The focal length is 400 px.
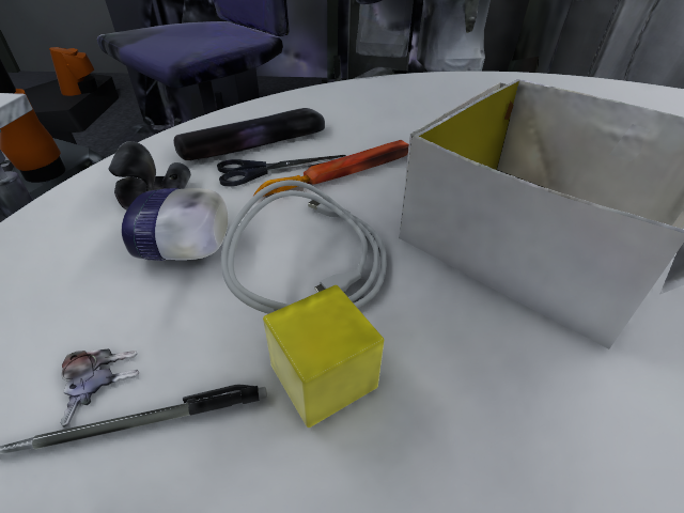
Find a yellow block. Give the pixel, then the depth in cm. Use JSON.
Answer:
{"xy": [331, 374], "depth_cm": 20.4}

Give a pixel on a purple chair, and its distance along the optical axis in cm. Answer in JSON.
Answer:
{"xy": [192, 50], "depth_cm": 133.1}

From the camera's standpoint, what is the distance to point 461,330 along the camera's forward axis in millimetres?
281

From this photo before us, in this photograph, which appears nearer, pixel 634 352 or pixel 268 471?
pixel 268 471

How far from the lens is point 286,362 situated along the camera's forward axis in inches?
8.28

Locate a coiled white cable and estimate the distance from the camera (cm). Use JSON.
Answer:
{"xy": [233, 284], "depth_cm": 25.0}

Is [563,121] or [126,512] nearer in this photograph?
[126,512]

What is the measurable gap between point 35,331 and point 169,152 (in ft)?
0.882

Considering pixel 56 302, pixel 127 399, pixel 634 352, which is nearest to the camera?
pixel 127 399

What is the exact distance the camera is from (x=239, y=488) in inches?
7.98

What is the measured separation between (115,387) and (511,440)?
23.4 centimetres

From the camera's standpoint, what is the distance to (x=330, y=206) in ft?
1.157

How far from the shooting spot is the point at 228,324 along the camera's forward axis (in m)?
0.282

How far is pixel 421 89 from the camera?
658 millimetres

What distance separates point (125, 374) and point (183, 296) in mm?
71

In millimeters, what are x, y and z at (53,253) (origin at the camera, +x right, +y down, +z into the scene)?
(-242, -2, 337)

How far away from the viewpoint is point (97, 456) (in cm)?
21.4

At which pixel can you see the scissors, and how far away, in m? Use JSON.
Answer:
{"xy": [258, 168], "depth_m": 0.439}

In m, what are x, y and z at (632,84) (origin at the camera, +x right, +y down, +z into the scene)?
(0.499, -0.295, 0.689)

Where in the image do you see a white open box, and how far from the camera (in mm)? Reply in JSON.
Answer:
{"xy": [574, 195], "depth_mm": 408}

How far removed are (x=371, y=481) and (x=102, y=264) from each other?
267 mm

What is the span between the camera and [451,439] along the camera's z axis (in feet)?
0.731
